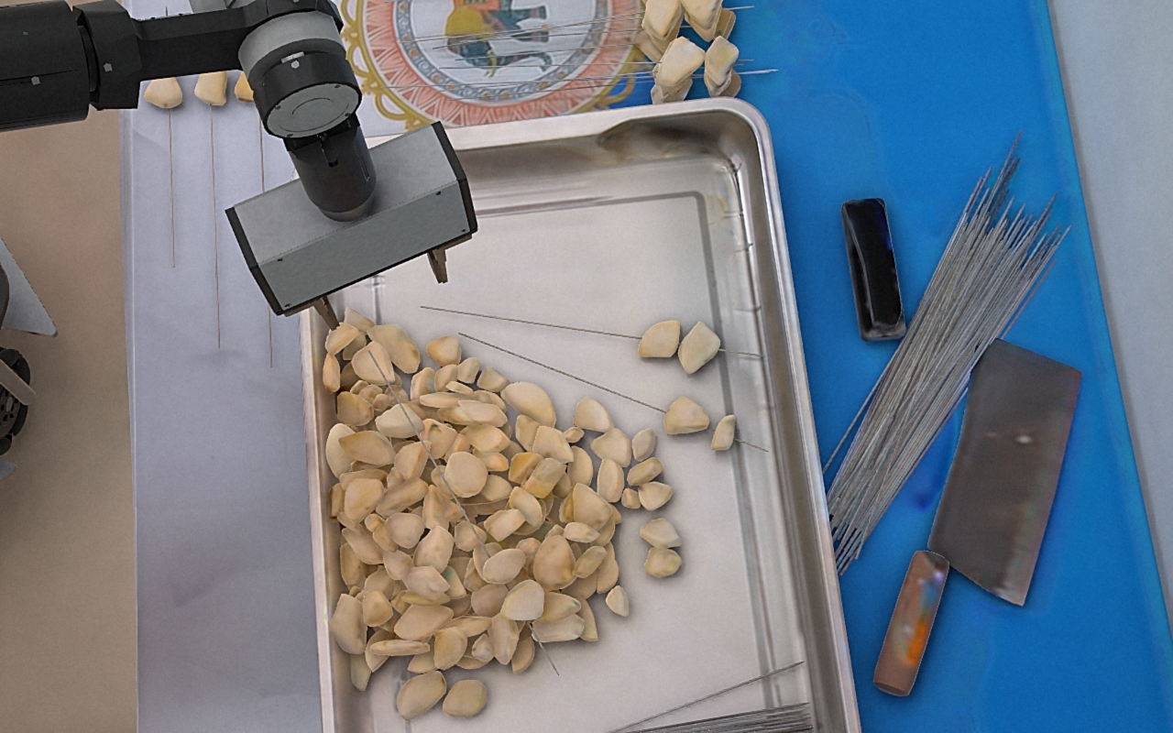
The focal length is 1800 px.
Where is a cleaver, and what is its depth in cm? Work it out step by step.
Pixel: (990, 478)
Edges: (935, 513), (1040, 546)
Apparent size = sqrt((1040 - 935)^2 + (546 - 513)^2) = 110 px
Actual size ≈ 8.5 cm
Distance = focal length * actual size / apparent size = 1800 * 8.5 / 110 = 139.1 cm
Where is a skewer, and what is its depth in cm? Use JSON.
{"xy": [502, 565], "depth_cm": 135.7}
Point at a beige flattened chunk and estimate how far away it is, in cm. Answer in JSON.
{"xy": [424, 584], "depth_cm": 136.0}
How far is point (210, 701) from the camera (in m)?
1.394
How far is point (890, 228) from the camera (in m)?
1.503
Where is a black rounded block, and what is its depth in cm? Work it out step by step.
Pixel: (876, 262)
Edges: (862, 198), (884, 339)
Apparent size = sqrt((884 - 862)^2 + (339 - 198)^2) = 143 px
Actual size ≈ 11.9 cm
Distance = focal length * actual size / apparent size = 1800 * 11.9 / 143 = 149.8 cm
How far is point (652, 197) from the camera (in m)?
1.514
